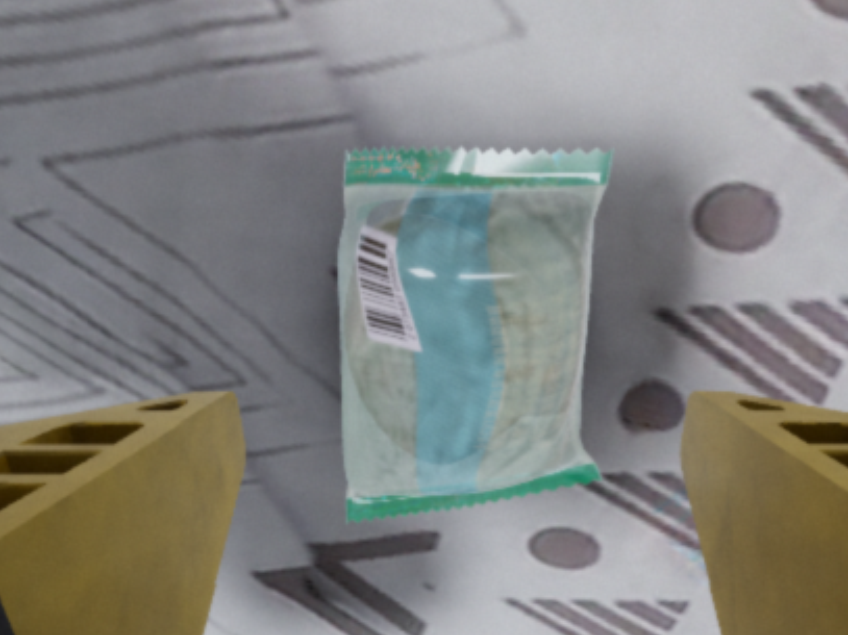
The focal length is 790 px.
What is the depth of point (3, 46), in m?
0.14
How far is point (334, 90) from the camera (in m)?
0.14
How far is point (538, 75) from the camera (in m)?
0.13
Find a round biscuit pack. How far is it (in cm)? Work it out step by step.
Pixel: (419, 296)
Endpoints: (340, 334), (585, 337)
Size in the image = sqrt((585 - 340)^2 + (337 - 334)^2) = 245 px
Real size ≈ 4.4 cm
Depth = focal length * real size / size in the image = 790 * 4.4 / 245 = 14.2 cm
